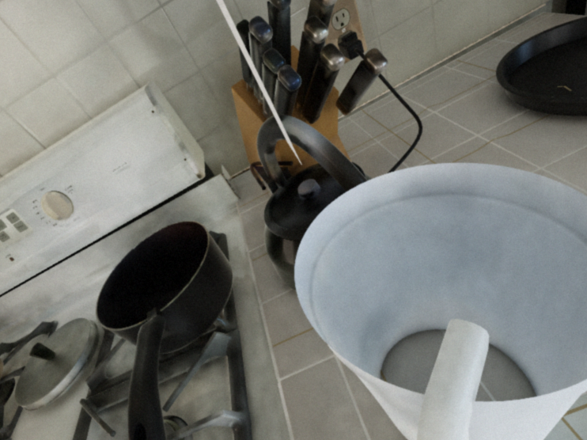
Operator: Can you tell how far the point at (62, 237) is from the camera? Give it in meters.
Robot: 0.550 m
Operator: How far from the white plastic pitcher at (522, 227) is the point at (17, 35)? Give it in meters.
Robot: 0.699 m
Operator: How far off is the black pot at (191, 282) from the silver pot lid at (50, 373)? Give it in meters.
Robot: 0.342 m
